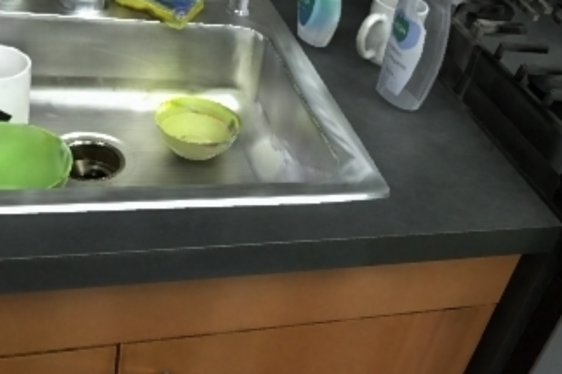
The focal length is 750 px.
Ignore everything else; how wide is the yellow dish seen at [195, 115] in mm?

110

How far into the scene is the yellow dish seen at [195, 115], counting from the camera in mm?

1045

